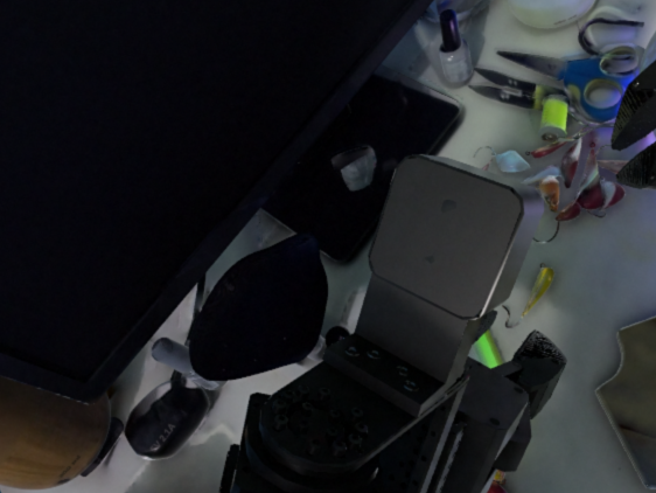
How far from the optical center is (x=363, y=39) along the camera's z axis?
45.9cm

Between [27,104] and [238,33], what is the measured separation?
14.2cm

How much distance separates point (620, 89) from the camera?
1.603ft

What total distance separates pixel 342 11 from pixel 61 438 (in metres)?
0.408

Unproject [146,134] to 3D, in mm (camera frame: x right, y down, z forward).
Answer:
(-118, -72, 361)

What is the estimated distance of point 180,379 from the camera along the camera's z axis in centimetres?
49.5

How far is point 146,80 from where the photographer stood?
1.129 ft

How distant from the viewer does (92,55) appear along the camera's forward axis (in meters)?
0.315

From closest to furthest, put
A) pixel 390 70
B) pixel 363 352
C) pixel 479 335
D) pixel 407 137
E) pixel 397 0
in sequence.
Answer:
pixel 363 352
pixel 479 335
pixel 397 0
pixel 407 137
pixel 390 70

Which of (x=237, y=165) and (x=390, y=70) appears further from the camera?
(x=390, y=70)

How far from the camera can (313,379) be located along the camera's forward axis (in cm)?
18.6

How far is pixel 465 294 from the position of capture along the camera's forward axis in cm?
18.4

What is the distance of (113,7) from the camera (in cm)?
31.1

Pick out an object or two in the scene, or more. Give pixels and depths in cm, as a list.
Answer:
- blue scissors (584,71): 50.7 cm
- white nail polish bottle (451,63): 53.2 cm

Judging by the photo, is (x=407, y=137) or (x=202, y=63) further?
(x=407, y=137)

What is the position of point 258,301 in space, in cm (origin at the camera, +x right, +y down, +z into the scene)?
(-4.4, 3.5, 35.8)

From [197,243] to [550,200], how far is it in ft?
0.946

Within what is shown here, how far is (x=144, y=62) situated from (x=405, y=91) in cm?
29.2
